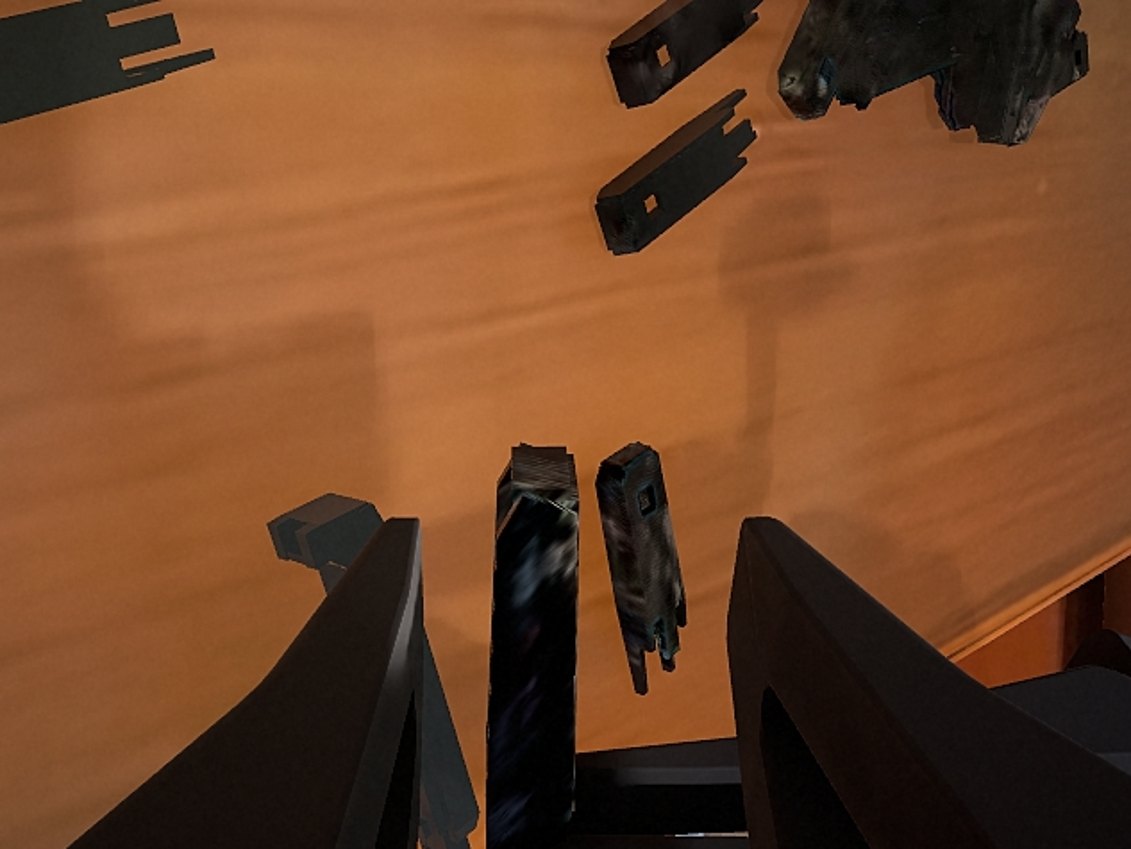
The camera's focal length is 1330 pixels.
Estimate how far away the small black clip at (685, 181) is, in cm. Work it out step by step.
Physical span ≈ 1.5 cm
Endpoints: (657, 145), (702, 202)
Apparent span = √((702 − 657)² + (202 − 145)²) = 73 px
Depth = focal length × physical span / apparent span = 1330 × 1.5 / 73 = 27.3 cm
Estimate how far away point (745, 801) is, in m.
0.11
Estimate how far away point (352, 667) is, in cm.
8.3
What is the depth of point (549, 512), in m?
0.13
